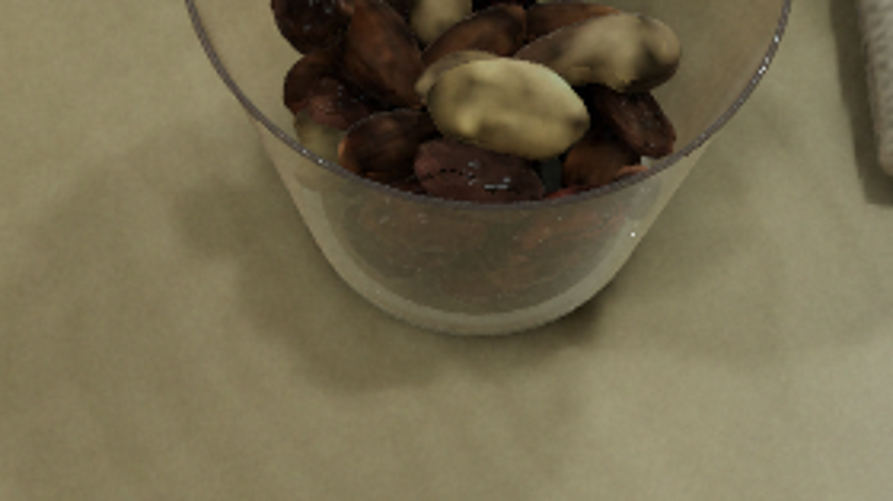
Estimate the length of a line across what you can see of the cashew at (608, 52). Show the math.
True size ≈ 2.5 cm
Opposite edges: (516, 52), (681, 52)
Apparent size = 681 - 516 = 165 px
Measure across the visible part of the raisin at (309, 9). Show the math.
True size ≈ 1.2 cm
Opposite edges: (271, 9), (354, 9)
Apparent size = 354 - 271 = 83 px
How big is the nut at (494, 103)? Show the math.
True size ≈ 2.5 cm
Opposite edges: (427, 90), (589, 122)
Apparent size = √((589 - 427)² + (122 - 90)²) = 165 px
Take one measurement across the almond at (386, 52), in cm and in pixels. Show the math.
True size ≈ 1.3 cm
Opposite edges: (344, 35), (424, 68)
Apparent size = √((424 - 344)² + (68 - 35)²) = 87 px
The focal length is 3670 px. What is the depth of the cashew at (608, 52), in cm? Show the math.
Depth = focal length × true size / apparent size = 3670 × 2.5 / 165 = 55.6 cm
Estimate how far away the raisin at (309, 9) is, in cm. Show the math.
Depth = focal length × true size / apparent size = 3670 × 1.2 / 83 = 53.1 cm
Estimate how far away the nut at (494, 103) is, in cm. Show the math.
Depth = focal length × true size / apparent size = 3670 × 2.5 / 165 = 55.6 cm
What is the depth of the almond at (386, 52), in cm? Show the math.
Depth = focal length × true size / apparent size = 3670 × 1.3 / 87 = 54.8 cm
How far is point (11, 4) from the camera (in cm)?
58.6
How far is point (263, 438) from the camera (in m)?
0.552
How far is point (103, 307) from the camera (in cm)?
56.0
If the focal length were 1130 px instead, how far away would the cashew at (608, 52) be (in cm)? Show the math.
Depth = focal length × true size / apparent size = 1130 × 2.5 / 165 = 17.1 cm
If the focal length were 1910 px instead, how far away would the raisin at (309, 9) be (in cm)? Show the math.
Depth = focal length × true size / apparent size = 1910 × 1.2 / 83 = 27.6 cm
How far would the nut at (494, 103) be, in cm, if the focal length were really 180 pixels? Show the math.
Depth = focal length × true size / apparent size = 180 × 2.5 / 165 = 2.7 cm
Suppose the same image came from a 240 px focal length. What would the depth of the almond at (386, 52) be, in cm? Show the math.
Depth = focal length × true size / apparent size = 240 × 1.3 / 87 = 3.6 cm
